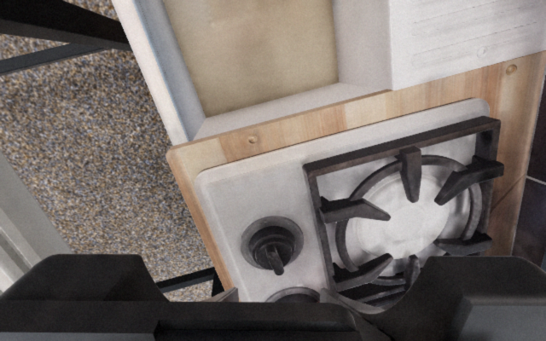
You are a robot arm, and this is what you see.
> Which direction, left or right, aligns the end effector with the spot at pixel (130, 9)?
left
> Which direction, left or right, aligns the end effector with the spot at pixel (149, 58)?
left
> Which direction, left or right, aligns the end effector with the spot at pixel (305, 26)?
right
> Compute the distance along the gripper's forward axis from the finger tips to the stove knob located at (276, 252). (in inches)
1.1 in
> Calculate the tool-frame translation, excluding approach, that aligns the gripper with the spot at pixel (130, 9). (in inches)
3.5 in left, 6.0 in up
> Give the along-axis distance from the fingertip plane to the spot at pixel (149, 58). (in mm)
65 mm
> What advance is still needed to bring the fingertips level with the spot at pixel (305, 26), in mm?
168 mm
